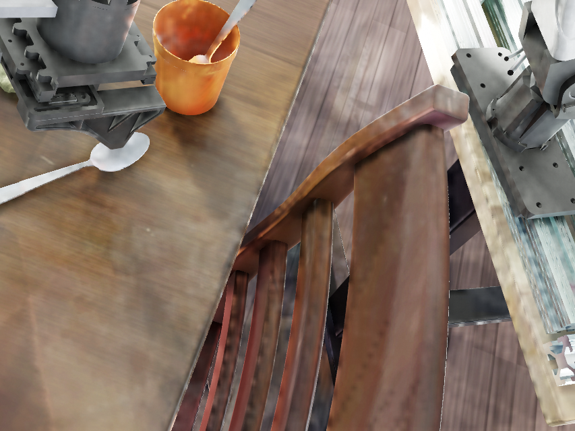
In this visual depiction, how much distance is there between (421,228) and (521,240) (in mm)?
258

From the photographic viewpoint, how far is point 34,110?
37.4cm

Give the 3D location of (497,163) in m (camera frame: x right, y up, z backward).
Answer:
(0.206, 0.051, -0.597)

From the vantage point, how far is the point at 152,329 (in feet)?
1.594

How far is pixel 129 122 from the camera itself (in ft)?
1.538

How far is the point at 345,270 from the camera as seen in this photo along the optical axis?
1.291m

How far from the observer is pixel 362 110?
1657 millimetres

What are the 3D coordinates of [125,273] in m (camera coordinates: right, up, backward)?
(-0.135, -0.049, -0.502)

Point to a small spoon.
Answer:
(236, 16)

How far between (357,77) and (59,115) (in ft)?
4.621

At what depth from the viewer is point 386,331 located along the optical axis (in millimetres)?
366

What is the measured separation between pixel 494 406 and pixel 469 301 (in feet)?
0.813

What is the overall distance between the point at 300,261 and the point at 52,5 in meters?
0.278

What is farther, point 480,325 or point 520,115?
point 480,325

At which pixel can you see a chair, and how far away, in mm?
(382, 348), 362 mm

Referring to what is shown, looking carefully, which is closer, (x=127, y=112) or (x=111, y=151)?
(x=127, y=112)

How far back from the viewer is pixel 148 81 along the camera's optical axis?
0.430m

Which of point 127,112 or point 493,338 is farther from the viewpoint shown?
point 493,338

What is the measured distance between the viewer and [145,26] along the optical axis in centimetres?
63.1
